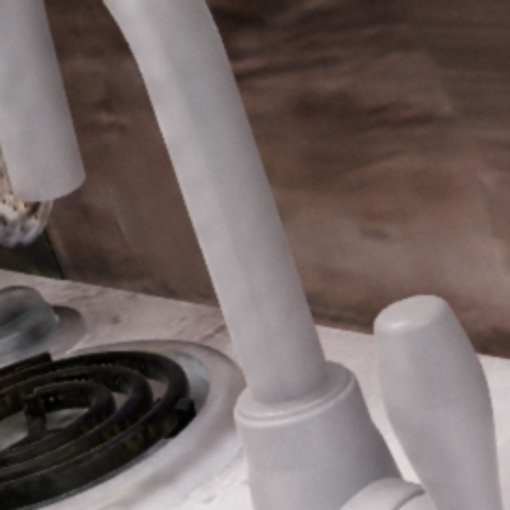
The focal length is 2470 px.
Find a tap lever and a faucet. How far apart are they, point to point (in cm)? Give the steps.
Tap lever: pixel (415, 363), depth ≈ 50.2 cm
Faucet: pixel (206, 176), depth ≈ 53.3 cm
Difference in the image plane ≈ 5.7 cm
Depth difference = 53.3 - 50.2 = 3.1 cm
Distance = √(difference in the image plane² + depth difference²) = √(5.7² + 3.1²) = 6.5 cm
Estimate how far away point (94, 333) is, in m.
0.861
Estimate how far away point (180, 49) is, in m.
0.523
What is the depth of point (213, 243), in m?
0.541
